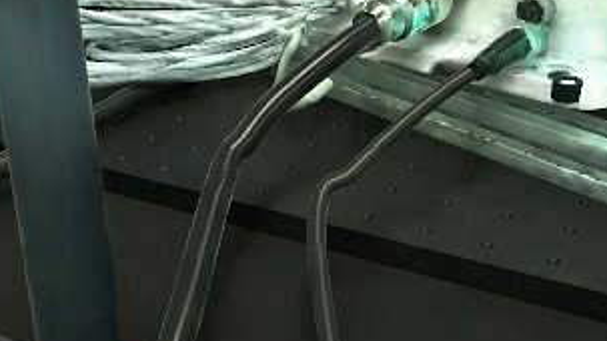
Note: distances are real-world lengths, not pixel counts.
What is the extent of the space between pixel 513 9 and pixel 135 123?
0.195m

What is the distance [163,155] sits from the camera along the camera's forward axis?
477 millimetres

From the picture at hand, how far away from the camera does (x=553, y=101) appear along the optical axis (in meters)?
0.428

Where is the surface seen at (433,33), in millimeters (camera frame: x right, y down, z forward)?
(61, -65, 479)

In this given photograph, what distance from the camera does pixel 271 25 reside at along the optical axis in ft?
1.795

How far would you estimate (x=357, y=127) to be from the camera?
1.647 ft

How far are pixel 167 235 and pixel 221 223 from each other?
0.080 meters

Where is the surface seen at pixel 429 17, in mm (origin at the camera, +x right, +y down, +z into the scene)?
(56, -69, 454)

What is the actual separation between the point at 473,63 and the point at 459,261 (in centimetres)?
8.0

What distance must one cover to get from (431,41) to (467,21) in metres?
0.019

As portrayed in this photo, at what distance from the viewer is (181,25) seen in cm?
56.4

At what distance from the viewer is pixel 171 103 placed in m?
0.533

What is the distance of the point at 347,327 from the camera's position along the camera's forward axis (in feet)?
1.230

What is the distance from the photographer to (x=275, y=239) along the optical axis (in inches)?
16.97
